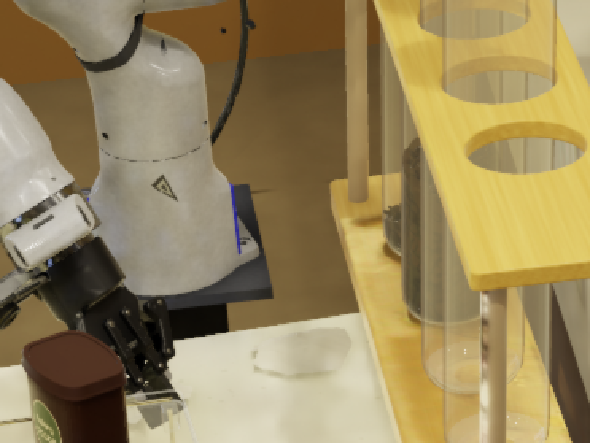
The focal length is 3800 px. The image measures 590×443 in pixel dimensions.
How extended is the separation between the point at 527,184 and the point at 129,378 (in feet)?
1.77

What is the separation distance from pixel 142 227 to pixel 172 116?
4.78 inches

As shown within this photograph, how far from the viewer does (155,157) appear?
12.059 feet

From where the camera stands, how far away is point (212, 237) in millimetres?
3736

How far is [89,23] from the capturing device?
3.60 meters

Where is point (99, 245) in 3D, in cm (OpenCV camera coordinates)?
(-17.6, 2.1, 340.3)

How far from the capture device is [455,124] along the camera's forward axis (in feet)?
10.25

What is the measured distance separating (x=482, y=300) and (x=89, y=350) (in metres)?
0.40

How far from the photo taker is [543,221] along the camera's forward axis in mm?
2956

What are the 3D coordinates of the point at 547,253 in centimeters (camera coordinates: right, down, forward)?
(19.3, 2.4, 290.8)

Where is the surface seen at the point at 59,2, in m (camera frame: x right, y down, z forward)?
(-0.223, -0.208, 3.596)

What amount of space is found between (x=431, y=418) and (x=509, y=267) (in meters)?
0.56

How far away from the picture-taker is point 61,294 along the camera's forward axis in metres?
3.39

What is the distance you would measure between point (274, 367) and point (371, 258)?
193mm

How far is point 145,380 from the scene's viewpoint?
3.44m

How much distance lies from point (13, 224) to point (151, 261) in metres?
0.36

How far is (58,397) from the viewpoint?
10.218 feet

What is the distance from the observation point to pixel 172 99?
3.65 meters
